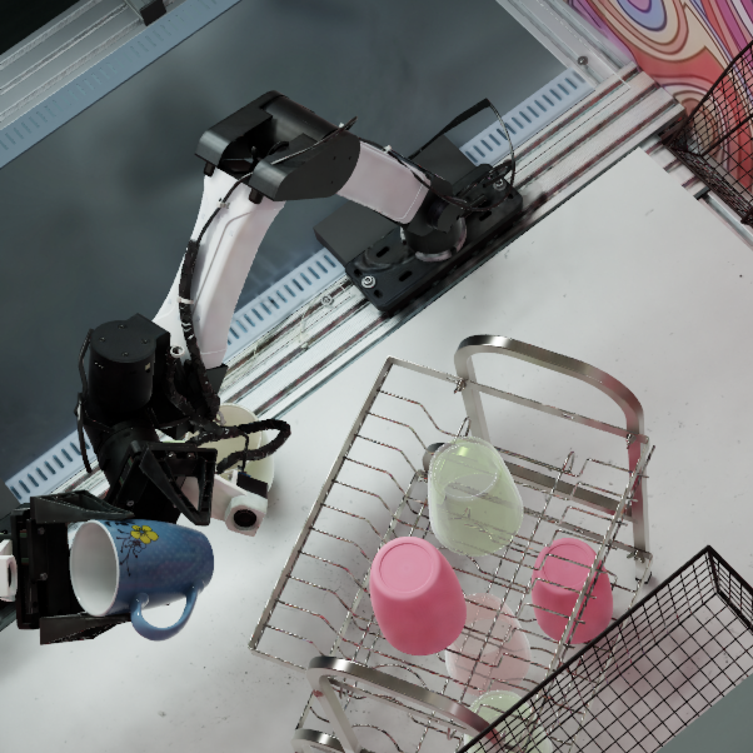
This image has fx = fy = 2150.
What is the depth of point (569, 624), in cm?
177.3
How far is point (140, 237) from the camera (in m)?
2.376
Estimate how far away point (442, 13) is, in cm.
246.3
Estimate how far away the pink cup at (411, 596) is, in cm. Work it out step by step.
Actual size ≈ 7.5 cm
Opposite edges: (372, 610), (458, 581)
Apparent size = √((458 − 372)² + (610 − 581)²) = 91 px
Distance from the camera = focal length × actual size ÷ apparent size = 2150 × 7.5 ÷ 91 = 177.2 cm
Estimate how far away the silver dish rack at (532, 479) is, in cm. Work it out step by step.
Actual size ≈ 25.9 cm
Opposite edges: (314, 504), (575, 632)
Apparent size = √((575 − 314)² + (632 − 504)²) = 291 px
Distance from the camera = focal length × actual size ÷ apparent size = 2150 × 25.9 ÷ 291 = 191.4 cm
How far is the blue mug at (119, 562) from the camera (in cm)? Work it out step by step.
Actual size ≈ 11.5 cm
Opposite edges: (72, 542), (197, 595)
Apparent size = √((197 − 72)² + (595 − 542)²) = 136 px
Distance from the camera = focal length × actual size ÷ apparent size = 2150 × 11.5 ÷ 136 = 181.8 cm
